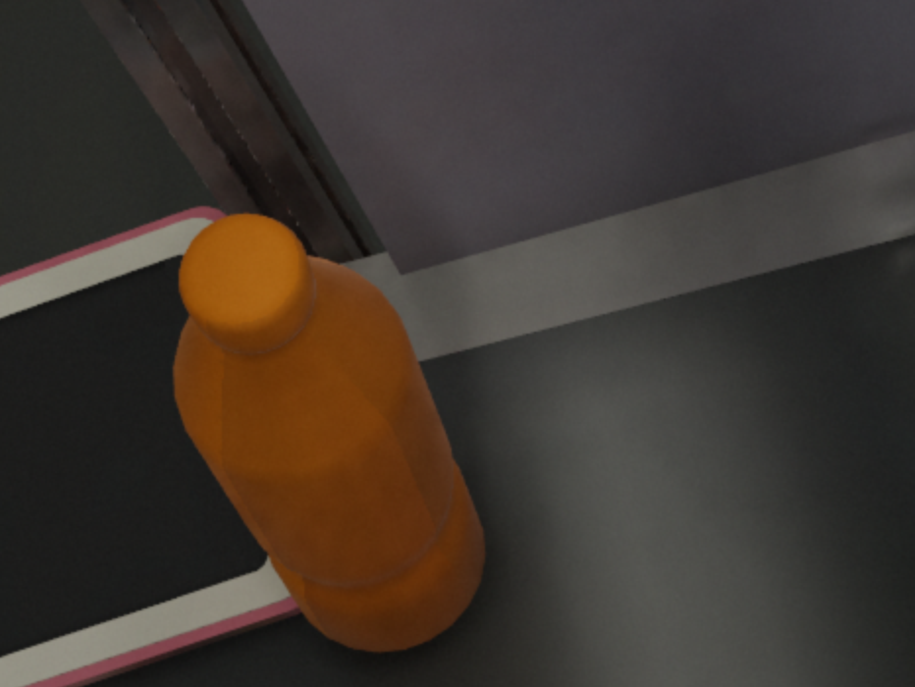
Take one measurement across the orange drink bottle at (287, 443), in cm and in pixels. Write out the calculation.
Real size ≈ 6.2 cm
Edge pixels: (212, 473), (427, 389)
Apparent size = √((427 - 212)² + (473 - 389)²) = 231 px
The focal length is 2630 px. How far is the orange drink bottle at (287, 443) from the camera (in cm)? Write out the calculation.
Distance = focal length · real size / apparent size = 2630 · 6.2 / 231 = 70.6 cm
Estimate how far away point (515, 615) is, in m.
0.82
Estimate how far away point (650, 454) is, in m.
0.83
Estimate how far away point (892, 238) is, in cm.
83.8
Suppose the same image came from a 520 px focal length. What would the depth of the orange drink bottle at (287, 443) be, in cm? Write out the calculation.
Distance = focal length · real size / apparent size = 520 · 6.2 / 231 = 14.0 cm
